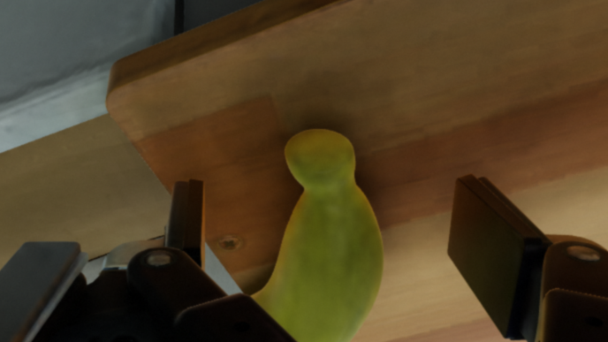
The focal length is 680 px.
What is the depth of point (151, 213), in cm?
33.8
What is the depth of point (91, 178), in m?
0.311
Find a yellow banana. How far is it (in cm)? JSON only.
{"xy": [320, 281], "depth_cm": 16.4}
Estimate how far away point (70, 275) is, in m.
0.112
